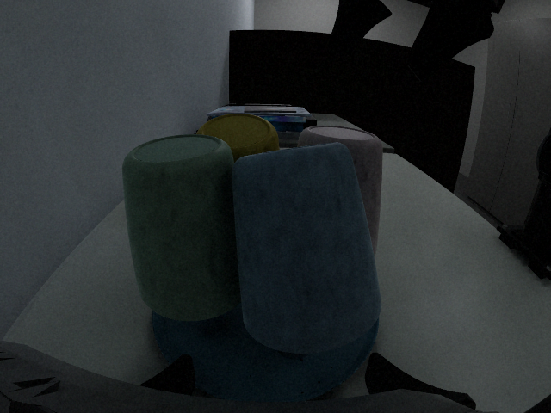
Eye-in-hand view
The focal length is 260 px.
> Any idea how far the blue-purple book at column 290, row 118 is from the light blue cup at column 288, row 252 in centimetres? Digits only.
65.4
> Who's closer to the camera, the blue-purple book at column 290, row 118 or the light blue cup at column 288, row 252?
light blue cup
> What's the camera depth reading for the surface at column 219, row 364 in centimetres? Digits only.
15.3
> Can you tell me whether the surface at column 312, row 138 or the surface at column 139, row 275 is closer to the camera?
surface at column 139, row 275
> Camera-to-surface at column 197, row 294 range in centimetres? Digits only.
12.4
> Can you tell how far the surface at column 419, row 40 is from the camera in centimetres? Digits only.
11.6
